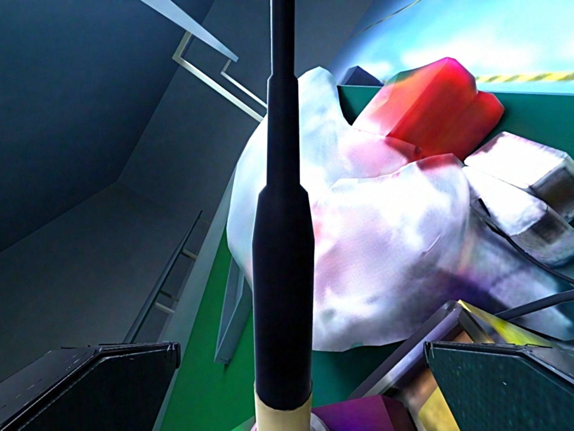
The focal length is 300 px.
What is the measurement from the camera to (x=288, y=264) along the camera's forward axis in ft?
0.22

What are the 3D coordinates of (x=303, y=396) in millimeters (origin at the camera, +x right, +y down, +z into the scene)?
(5, 50, 85)

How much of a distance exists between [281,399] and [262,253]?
0.04 metres

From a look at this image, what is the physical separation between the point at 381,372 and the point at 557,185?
170mm

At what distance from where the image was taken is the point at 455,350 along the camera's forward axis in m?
0.06

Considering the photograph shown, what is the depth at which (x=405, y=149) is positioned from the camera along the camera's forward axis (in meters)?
0.30

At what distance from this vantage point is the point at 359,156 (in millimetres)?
284

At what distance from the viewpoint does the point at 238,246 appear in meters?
0.41

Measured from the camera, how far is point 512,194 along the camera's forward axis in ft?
0.69

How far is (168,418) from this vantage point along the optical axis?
2.399 ft

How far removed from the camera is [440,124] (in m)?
0.32

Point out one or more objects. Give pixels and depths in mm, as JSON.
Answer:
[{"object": "red packet", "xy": [444, 116], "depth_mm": 317}]

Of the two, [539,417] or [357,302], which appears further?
[357,302]

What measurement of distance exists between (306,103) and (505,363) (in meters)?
0.84

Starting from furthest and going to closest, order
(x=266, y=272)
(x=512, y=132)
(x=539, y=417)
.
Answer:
(x=512, y=132) → (x=266, y=272) → (x=539, y=417)

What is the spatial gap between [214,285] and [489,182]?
1028 millimetres

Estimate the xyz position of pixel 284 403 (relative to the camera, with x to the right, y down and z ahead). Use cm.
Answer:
(-0.1, 5.1, 8.3)

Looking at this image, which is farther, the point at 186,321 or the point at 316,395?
the point at 186,321
